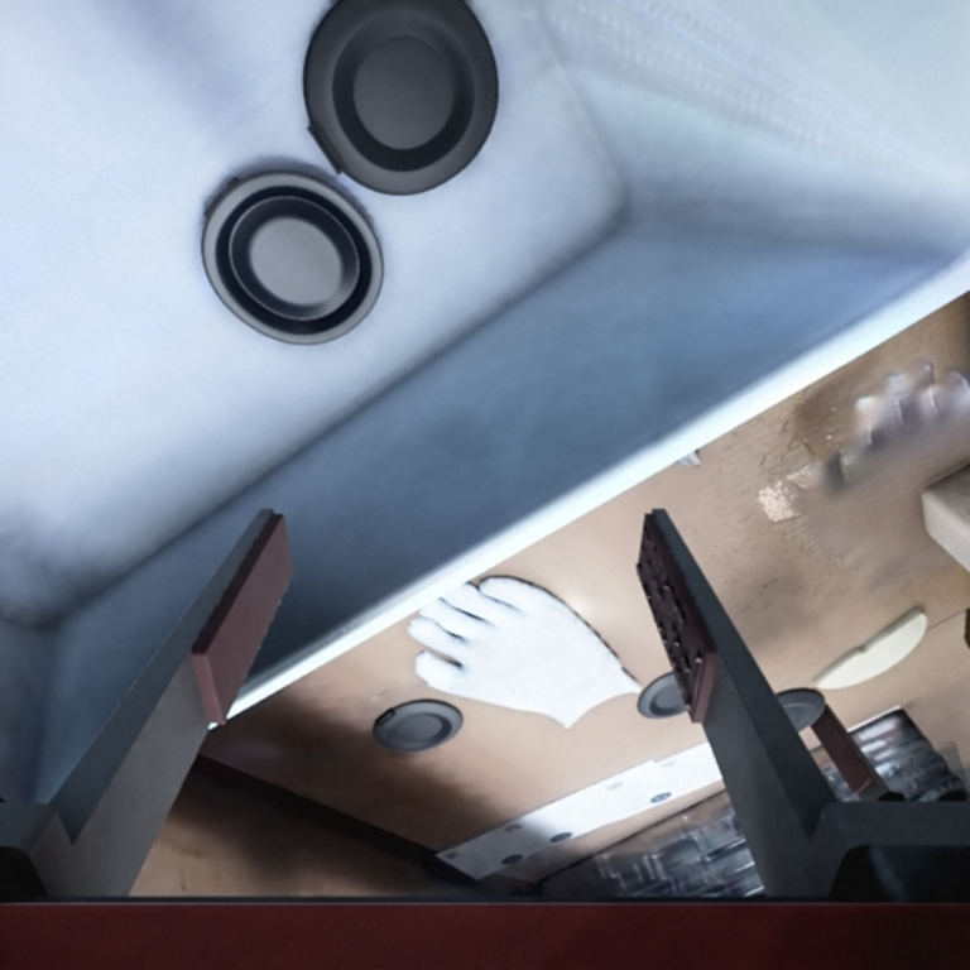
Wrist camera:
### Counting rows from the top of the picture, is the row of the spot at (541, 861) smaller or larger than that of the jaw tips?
Larger.

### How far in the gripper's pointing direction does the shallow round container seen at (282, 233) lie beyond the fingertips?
11.3 centimetres.

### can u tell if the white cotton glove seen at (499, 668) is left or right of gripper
Right.

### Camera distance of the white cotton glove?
44.9 centimetres.

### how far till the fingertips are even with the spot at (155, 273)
10.9 centimetres.

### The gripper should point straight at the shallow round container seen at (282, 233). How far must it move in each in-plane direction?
Left: 7.1 centimetres and up: 6.7 centimetres.

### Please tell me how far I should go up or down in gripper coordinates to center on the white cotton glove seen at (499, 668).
Down: 22.2 centimetres.

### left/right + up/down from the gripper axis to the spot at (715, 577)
Right: 16.6 centimetres and down: 16.9 centimetres.

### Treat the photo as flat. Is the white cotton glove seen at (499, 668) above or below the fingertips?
Below.

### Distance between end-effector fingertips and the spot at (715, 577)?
32.7 centimetres.

